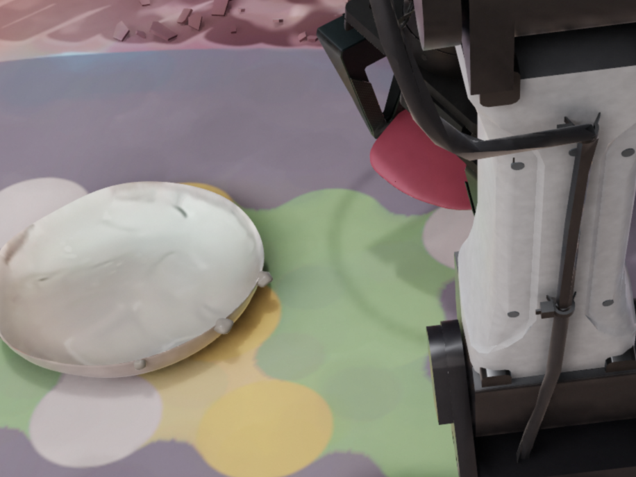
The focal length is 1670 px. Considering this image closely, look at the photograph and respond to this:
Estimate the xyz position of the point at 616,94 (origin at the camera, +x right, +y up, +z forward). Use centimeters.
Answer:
(8.5, 4.1, 47.5)

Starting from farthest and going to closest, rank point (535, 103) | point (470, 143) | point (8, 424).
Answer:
point (8, 424)
point (535, 103)
point (470, 143)

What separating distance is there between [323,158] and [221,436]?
9.06 inches

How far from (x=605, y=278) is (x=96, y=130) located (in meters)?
0.545

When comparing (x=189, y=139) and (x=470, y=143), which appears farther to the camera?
(x=189, y=139)

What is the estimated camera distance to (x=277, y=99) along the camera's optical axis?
3.473 feet

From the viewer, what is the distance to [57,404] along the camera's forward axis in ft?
2.847

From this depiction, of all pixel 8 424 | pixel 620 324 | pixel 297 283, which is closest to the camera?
pixel 620 324

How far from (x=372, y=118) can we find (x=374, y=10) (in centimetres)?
48.1

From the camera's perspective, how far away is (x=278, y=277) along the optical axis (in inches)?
36.43

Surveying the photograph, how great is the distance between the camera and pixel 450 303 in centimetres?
89.2

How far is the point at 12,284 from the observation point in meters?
0.929

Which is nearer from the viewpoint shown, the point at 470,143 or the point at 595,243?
the point at 470,143

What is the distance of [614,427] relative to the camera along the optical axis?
26.76 inches

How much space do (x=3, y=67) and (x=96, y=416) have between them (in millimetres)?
351

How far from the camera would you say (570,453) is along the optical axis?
67.2 centimetres

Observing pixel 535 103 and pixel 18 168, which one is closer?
pixel 535 103

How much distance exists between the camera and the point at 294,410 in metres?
0.844

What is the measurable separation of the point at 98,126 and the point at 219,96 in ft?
0.258

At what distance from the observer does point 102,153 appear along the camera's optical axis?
1036 mm

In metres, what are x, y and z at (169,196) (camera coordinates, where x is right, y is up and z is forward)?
(-0.086, 0.024, 0.964)

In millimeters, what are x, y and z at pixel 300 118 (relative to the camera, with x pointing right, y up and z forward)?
(-11, 75, 1040)

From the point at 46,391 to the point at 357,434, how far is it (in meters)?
0.171
